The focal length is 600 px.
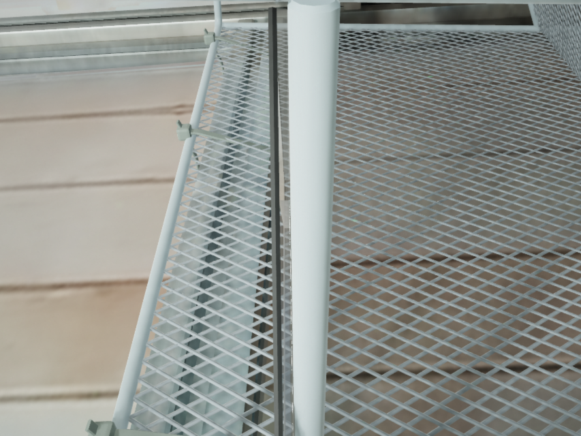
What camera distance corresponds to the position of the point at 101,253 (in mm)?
271

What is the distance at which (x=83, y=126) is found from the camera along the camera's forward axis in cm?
35.7

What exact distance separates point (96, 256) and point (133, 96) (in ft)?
0.47

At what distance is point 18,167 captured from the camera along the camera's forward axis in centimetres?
33.1

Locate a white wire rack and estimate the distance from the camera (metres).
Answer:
(312, 312), 0.061 metres

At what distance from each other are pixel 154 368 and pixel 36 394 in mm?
83

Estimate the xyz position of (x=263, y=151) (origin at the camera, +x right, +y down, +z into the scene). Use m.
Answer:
(-0.011, -0.026, 0.237)

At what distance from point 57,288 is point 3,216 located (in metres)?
0.07

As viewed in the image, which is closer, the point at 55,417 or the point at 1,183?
the point at 55,417

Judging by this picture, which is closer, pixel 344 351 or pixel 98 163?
pixel 344 351

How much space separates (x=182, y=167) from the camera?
8.93 inches

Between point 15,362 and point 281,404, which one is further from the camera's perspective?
point 15,362

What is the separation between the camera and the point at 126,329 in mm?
235

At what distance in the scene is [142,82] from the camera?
388mm

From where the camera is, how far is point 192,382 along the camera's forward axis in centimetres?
17.3

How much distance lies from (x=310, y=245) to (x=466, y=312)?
0.13m

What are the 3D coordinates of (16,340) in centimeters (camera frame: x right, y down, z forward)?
(-10.7, 4.8, 23.6)

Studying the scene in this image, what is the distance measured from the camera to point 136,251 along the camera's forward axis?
270mm
